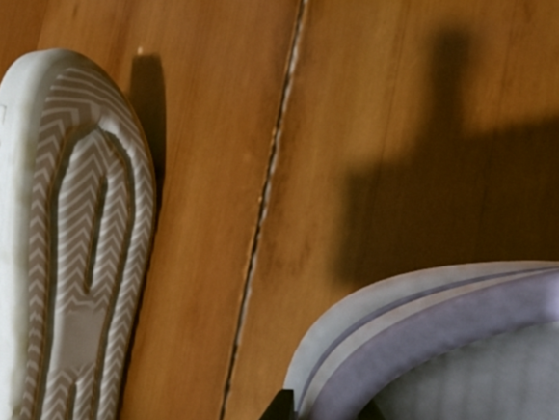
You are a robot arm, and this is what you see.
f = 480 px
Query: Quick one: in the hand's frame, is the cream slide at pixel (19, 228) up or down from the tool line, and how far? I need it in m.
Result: Move the gripper 0.012 m down.
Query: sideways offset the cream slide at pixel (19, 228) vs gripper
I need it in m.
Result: 0.142 m left, roughly.
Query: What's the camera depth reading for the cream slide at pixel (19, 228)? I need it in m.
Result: Depth: 0.223 m.
